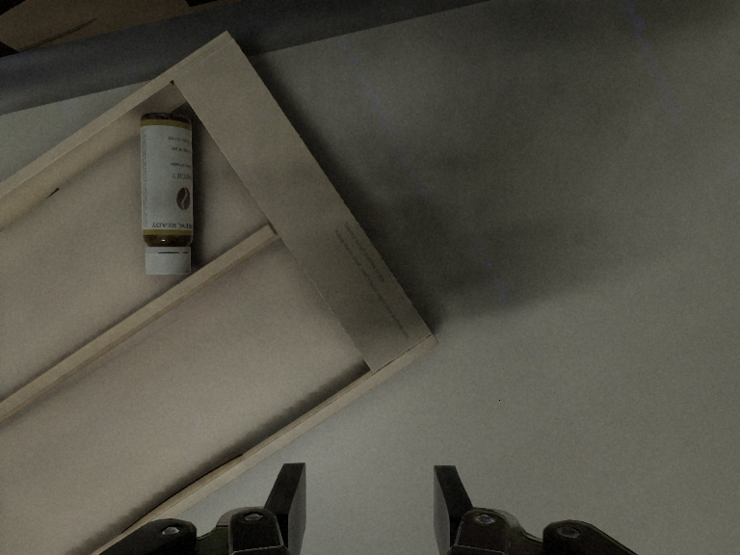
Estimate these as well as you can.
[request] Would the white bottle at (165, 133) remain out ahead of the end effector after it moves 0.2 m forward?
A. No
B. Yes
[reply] A
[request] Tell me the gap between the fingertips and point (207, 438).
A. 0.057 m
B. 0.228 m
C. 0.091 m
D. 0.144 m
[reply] D
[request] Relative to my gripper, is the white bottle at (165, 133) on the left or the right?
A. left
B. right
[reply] A
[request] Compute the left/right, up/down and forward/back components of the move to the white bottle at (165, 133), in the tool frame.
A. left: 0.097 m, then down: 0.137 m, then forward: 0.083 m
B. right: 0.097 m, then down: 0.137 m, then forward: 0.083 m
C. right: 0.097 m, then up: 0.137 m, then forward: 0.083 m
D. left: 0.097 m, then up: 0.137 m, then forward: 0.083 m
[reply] D
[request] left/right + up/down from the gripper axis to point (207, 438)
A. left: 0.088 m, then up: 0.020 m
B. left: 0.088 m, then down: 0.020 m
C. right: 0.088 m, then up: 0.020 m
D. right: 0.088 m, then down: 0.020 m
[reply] B
